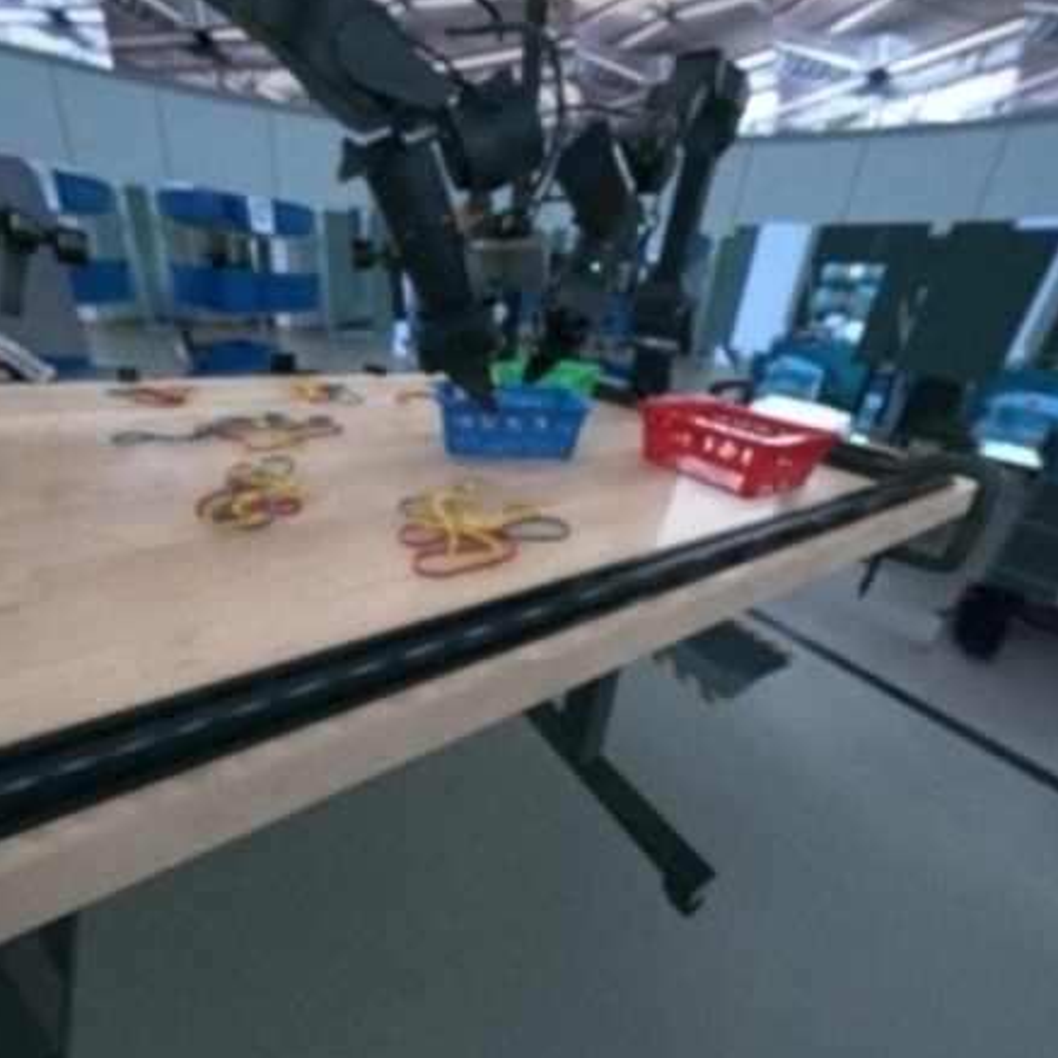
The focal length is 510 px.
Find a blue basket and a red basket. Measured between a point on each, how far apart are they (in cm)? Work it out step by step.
Blue basket: pixel (559, 438), depth ≈ 49.8 cm
Red basket: pixel (754, 477), depth ≈ 42.9 cm
Difference across the image ≈ 16.2 cm
Depth difference = 49.8 − 42.9 = 6.9 cm
Straight-line distance = √(difference across the image² + depth difference²) = √(16.2² + 6.9²) = 17.6 cm
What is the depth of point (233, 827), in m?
0.181
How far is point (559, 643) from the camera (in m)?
0.248
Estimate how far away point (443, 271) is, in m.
0.386
